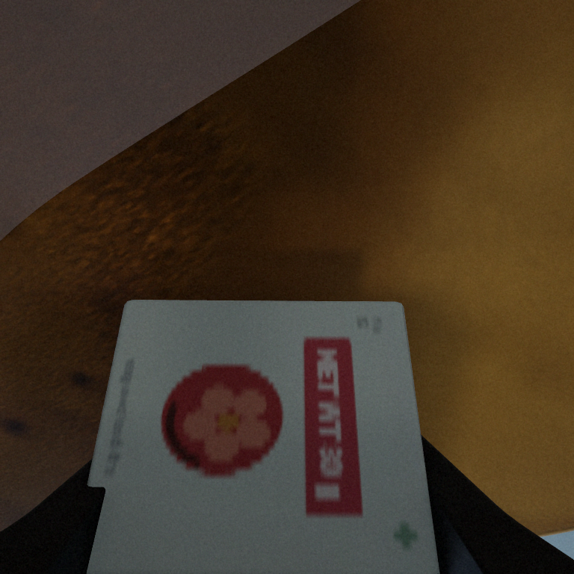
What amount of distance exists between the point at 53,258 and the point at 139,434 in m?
0.06

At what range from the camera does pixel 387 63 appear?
0.12 m

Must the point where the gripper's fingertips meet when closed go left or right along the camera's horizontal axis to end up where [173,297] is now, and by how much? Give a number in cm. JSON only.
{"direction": "left", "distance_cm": 2.2}

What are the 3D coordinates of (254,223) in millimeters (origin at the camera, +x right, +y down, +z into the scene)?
(-7, -13, 138)

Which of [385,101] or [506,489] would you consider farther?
[506,489]

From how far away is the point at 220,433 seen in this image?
9.1 centimetres

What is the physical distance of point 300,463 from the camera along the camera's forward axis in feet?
0.29

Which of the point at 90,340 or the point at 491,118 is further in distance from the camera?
the point at 90,340

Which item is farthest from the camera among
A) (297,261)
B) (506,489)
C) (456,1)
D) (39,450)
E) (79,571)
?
(506,489)

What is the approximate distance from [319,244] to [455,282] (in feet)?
0.11

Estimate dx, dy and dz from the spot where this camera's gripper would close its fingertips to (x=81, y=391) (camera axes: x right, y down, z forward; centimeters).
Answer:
(-4.7, -0.3, 4.8)

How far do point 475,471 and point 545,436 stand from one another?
0.85 inches

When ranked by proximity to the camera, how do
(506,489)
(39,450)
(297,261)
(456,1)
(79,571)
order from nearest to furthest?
(79,571) → (456,1) → (297,261) → (39,450) → (506,489)

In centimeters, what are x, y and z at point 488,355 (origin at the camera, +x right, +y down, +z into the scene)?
(4.9, 1.7, 16.5)

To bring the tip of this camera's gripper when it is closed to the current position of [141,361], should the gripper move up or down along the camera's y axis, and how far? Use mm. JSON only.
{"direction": "up", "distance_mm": 18}

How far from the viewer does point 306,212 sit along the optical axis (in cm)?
13.7

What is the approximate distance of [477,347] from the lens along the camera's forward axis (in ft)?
0.53

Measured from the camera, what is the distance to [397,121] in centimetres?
12.7

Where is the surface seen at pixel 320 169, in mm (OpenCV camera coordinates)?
(7, -23, 132)

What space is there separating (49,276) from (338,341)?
7.2cm

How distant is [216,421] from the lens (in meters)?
0.09

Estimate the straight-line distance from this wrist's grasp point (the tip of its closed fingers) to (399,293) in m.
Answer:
0.05

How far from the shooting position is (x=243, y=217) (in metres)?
0.14

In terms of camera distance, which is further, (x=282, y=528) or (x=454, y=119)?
(x=454, y=119)

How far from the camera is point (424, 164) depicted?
0.13m

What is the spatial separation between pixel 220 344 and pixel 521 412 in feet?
0.36

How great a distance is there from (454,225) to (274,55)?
52 millimetres
